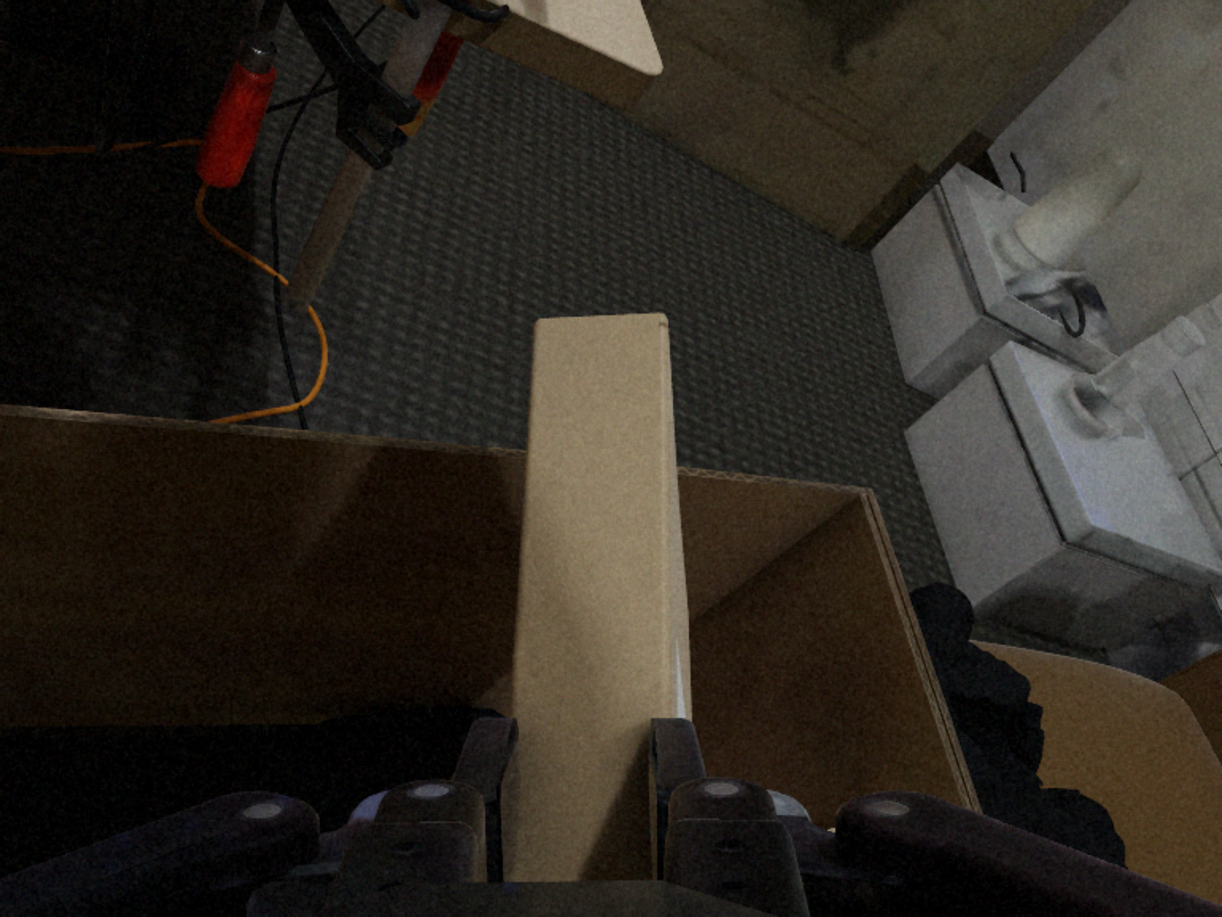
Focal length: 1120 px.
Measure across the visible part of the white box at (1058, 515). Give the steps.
True size ~ 50.8 cm
Opposite edges: (980, 366), (1121, 636)
Size in the image = sqrt((1121 - 980)**2 + (636 - 366)**2) = 305 px
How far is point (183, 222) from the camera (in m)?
1.356
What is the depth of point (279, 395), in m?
1.278
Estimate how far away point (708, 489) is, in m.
0.370
